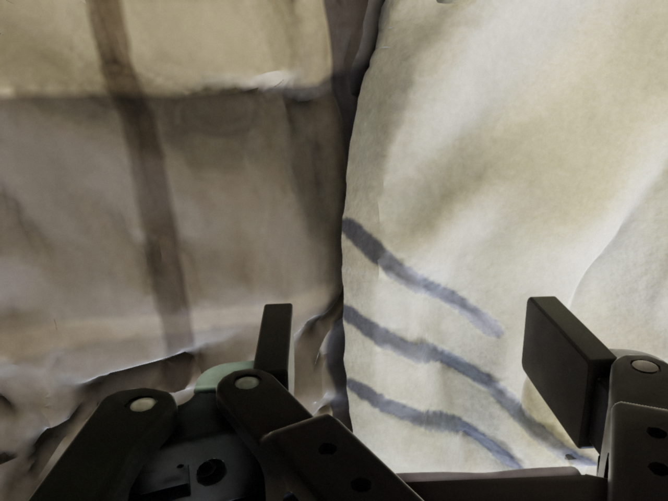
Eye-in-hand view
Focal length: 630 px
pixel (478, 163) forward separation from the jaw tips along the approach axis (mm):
46
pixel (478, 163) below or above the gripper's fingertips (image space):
above
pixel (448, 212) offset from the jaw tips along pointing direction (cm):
4.0
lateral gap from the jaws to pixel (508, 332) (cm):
right 4.6
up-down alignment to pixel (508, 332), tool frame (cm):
down 2.6
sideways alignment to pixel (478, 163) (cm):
right 3.0
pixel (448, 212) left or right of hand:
right
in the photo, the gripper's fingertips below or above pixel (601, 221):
below
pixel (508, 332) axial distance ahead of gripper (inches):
1.9
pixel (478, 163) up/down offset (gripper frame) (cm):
up 3.6
